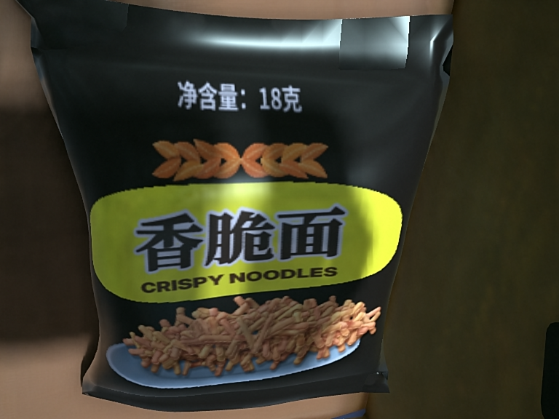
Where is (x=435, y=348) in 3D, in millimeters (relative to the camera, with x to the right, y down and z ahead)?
(48, 43, 176)

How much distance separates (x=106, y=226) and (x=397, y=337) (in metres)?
0.117

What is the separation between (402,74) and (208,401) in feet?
0.331

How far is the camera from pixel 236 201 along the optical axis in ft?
0.388

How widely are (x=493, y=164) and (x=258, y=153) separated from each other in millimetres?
65

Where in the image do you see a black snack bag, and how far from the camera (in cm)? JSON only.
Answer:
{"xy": [252, 284], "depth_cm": 12.9}

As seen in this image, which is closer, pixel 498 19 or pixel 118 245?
pixel 118 245

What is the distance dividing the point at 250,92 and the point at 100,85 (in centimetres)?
3.1

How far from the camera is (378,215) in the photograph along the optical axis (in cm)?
12.9

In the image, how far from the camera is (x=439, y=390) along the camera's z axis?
0.577 feet

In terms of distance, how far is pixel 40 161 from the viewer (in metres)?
0.139

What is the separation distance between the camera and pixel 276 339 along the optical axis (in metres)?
0.137

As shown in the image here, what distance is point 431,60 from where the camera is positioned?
0.130 metres

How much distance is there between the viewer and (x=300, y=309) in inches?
5.37

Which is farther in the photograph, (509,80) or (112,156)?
(509,80)

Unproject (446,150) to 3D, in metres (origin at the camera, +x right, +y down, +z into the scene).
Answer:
(0.048, -0.017, 0.164)

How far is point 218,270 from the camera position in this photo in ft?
0.409
